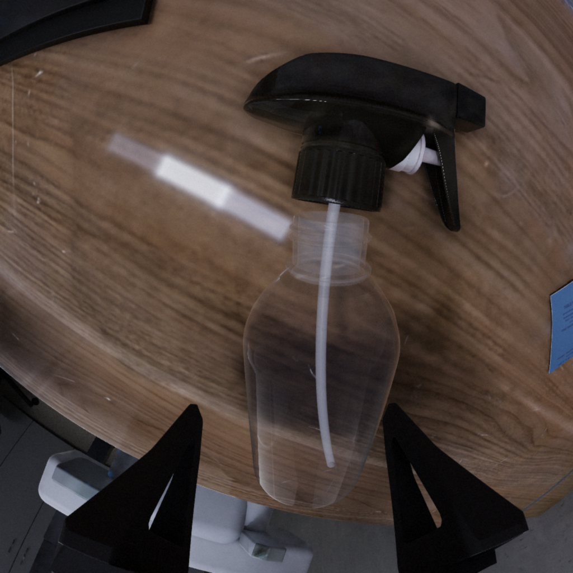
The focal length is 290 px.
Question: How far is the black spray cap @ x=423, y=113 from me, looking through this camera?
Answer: 82 mm.

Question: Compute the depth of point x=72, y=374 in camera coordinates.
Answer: 163 mm.

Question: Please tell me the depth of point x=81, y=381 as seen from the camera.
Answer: 166 mm.

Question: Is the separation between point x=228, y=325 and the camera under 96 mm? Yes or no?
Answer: No.

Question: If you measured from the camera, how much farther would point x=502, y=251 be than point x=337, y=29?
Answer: 36 mm.

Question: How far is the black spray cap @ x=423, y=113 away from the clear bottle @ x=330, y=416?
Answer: 107 mm.

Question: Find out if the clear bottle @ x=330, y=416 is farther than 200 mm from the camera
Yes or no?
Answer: No.

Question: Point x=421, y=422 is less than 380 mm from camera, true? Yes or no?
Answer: Yes.

